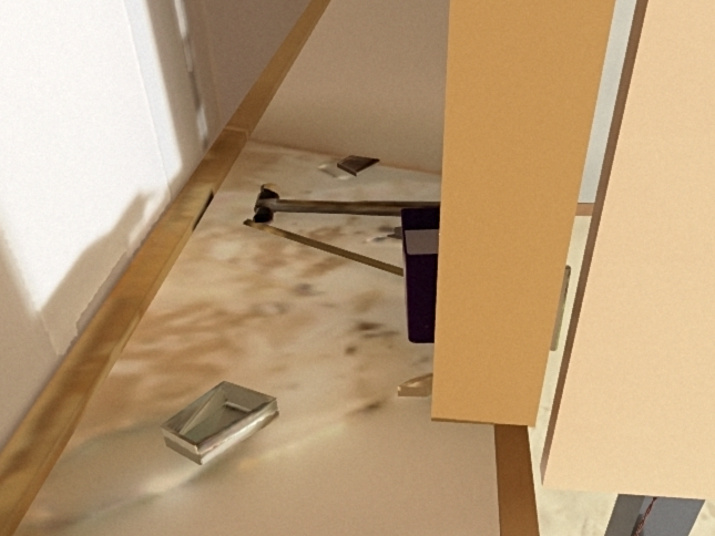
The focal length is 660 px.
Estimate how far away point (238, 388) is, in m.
0.513
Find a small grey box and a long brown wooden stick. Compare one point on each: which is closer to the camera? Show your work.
Small grey box: at (238, 404), depth ≈ 52.6 cm
Long brown wooden stick: at (356, 257), depth ≈ 68.8 cm
Depths: 52.6 < 68.8
Answer: small grey box
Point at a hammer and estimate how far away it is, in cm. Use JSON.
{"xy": [264, 203], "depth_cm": 75.9}
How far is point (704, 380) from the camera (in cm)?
49.8
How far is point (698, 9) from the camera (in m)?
0.343
